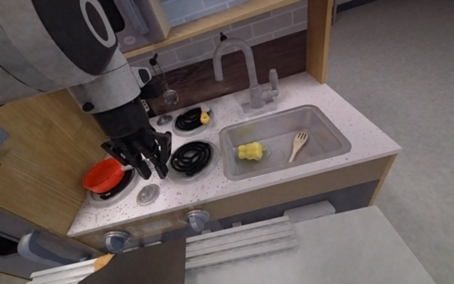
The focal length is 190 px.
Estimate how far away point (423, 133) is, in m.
1.047
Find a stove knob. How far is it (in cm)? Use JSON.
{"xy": [149, 192], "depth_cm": 41.6}
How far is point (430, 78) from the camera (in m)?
1.340
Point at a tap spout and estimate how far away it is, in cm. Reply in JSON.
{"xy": [254, 82], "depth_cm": 49.0}
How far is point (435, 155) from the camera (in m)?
0.945
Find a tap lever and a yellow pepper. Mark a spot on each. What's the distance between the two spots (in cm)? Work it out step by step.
Tap lever: pixel (273, 81), depth ≈ 49.5 cm
Yellow pepper: pixel (256, 152), depth ≈ 47.0 cm
Difference in the image plane ≈ 18.8 cm
Depth difference = 49.5 − 47.0 = 2.5 cm
Distance = √(difference in the image plane² + depth difference²) = √(18.8² + 2.5²) = 19.0 cm
